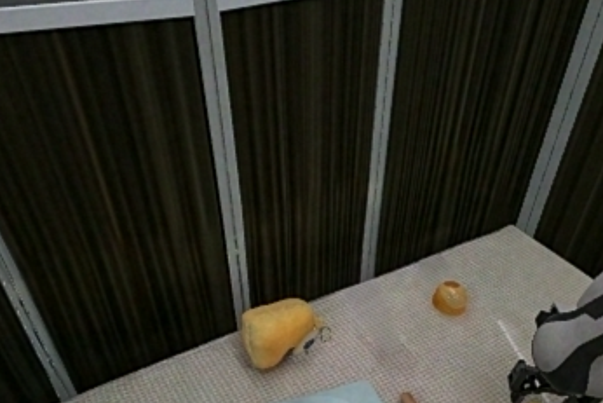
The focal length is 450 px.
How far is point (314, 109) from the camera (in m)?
0.930
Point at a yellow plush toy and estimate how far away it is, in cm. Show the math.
Pixel: (290, 316)
Opposite edges: (244, 344), (315, 315)
Size in pixels = sqrt((315 - 244)**2 + (344 - 315)**2) = 77 px
Actual size ~ 16.6 cm
Depth = focal length * actual size / size in pixels = 450 * 16.6 / 77 = 97.0 cm
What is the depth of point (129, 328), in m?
1.045
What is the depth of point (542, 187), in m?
1.498
